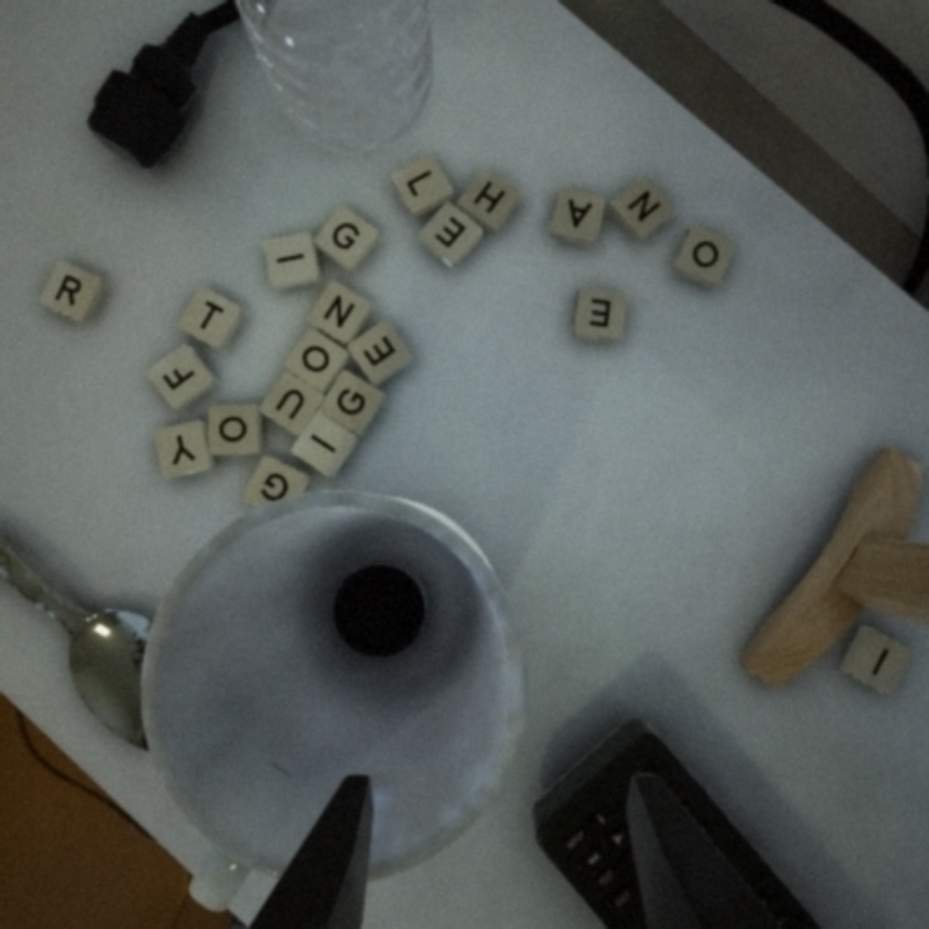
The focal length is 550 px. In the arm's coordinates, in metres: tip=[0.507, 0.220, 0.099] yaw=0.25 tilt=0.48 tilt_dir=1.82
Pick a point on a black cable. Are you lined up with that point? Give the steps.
Black cable: at (127, 109)
Where the gripper would land: (482, 650)
Gap right in the picture ~ -0.133 m
Gap up in the picture ~ 0.196 m
Picture right, in the arm's axes = (cos(yaw), sin(yaw)) = (cos(0.25), sin(0.25)) = (0.969, 0.247)
Picture up, in the arm's axes = (-sin(yaw), cos(yaw)) = (-0.247, 0.969)
Move = gap right * picture right + gap up * picture up = -0.133 * (0.969, 0.247) + 0.196 * (-0.247, 0.969) = (-0.177, 0.157) m
New position = tip + move = (0.507, 0.220) + (-0.177, 0.157) = (0.330, 0.377) m
Length of the move = sqrt((-0.177)**2 + 0.157**2) = 0.237 m
Lined up (within 0.02 m)? 0.237 >= 0.02, so no
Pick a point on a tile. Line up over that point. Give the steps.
Tile: at (300, 254)
Where the gripper would land: (482, 650)
Gap right in the picture ~ -0.072 m
Gap up in the picture ~ 0.147 m
Picture right, in the arm's axes = (cos(yaw), sin(yaw)) = (cos(0.25), sin(0.25)) = (0.969, 0.247)
Picture up, in the arm's axes = (-sin(yaw), cos(yaw)) = (-0.247, 0.969)
Move = gap right * picture right + gap up * picture up = -0.072 * (0.969, 0.247) + 0.147 * (-0.247, 0.969) = (-0.106, 0.125) m
New position = tip + move = (0.507, 0.220) + (-0.106, 0.125) = (0.401, 0.345) m
Length of the move = sqrt((-0.106)**2 + 0.125**2) = 0.164 m
Already lined up (within 0.02 m)? 0.164 >= 0.02, so no
